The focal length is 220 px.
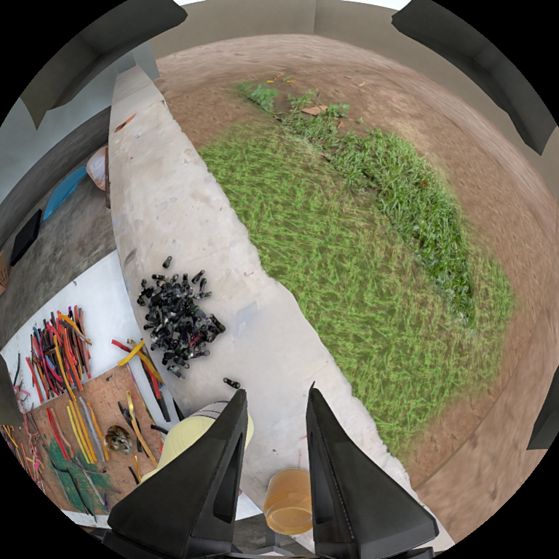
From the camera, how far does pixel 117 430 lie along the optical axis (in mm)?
256

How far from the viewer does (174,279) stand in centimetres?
30.0

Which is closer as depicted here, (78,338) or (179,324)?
(179,324)

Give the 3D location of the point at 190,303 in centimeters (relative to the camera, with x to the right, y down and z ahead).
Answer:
(-12.4, 3.4, 28.7)

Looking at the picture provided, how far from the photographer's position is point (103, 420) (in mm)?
271

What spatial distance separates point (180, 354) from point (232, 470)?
0.230 m

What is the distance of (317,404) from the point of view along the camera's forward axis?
0.074 metres

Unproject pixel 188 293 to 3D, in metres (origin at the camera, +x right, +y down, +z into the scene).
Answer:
(-0.128, 0.020, 0.291)

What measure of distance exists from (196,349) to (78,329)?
12.82 inches

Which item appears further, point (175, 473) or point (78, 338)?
point (78, 338)

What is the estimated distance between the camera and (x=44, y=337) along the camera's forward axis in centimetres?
28.2

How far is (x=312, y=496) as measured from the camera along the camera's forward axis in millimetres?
56

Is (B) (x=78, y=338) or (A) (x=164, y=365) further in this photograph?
(B) (x=78, y=338)

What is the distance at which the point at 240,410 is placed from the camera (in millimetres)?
71

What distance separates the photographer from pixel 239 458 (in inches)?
2.60

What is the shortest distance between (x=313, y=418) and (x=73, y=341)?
0.516 metres

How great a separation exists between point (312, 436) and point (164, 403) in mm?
345
